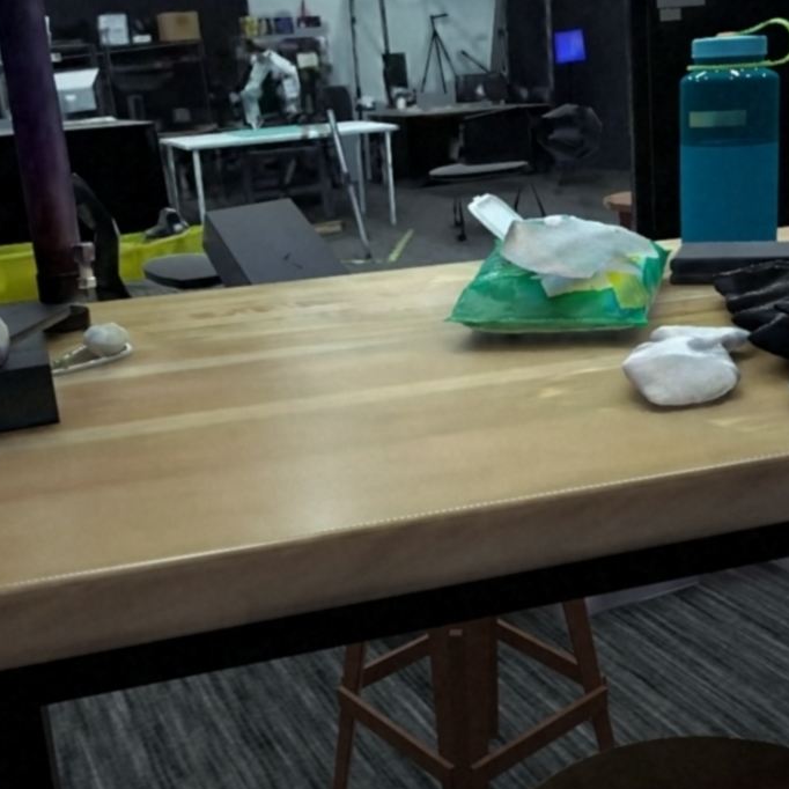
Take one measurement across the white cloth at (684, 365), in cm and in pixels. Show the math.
Real span: about 6.8 cm
Edges: (621, 365), (735, 365)
Span in pixels = 735 - 621 = 114 px
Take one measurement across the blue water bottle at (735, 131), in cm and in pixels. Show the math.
Real span: about 9.1 cm
Edges: (680, 125), (778, 136)
Span in pixels = sqrt((778 - 680)^2 + (136 - 125)^2) = 99 px
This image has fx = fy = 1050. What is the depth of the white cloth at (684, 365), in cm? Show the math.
Distance = focal length * real span / span in pixels = 1050 * 6.8 / 114 = 62.6 cm
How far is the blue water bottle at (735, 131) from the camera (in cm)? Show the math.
Distance = focal length * real span / span in pixels = 1050 * 9.1 / 99 = 96.5 cm
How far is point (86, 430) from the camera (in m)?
0.63
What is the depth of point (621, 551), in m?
0.52
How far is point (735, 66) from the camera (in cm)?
96.2
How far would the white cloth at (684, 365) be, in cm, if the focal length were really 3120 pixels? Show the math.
Distance = focal length * real span / span in pixels = 3120 * 6.8 / 114 = 186.1 cm
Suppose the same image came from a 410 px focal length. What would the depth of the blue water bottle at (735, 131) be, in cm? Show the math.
Distance = focal length * real span / span in pixels = 410 * 9.1 / 99 = 37.7 cm
